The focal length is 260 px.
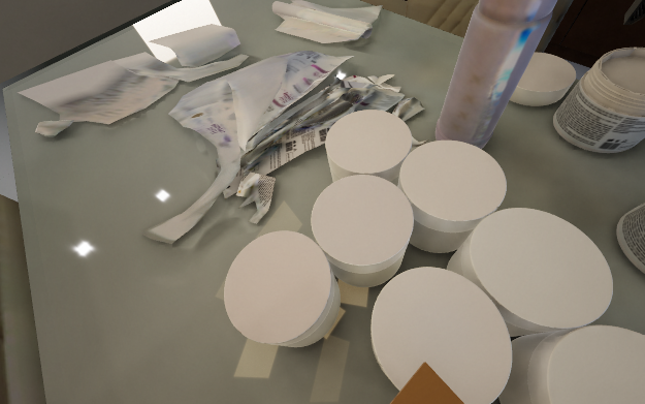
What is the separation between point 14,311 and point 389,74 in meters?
0.742

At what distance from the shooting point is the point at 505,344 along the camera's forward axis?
0.631ft

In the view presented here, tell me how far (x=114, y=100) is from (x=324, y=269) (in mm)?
659

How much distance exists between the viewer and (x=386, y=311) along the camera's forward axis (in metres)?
0.215

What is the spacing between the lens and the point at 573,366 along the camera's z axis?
0.180m

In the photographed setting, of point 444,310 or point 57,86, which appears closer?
point 444,310

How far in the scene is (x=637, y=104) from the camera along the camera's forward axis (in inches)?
11.57

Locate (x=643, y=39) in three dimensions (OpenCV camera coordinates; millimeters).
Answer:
(1492, -754, 1217)

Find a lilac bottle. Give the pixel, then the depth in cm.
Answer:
[504, 59], 26.1 cm

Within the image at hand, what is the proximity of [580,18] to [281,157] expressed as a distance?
6.120 ft

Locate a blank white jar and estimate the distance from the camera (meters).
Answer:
[381,276], 0.279 meters

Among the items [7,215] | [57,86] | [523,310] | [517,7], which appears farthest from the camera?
[57,86]

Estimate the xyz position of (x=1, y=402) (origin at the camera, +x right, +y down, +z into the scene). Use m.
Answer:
(-0.401, 0.250, 0.332)

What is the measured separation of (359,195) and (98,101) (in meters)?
0.681

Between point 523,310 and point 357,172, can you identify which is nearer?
point 523,310

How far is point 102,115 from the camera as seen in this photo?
0.574m

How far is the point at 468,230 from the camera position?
0.265m

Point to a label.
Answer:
[148,65]

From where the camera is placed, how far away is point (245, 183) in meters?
0.406

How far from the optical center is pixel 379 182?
0.278 meters
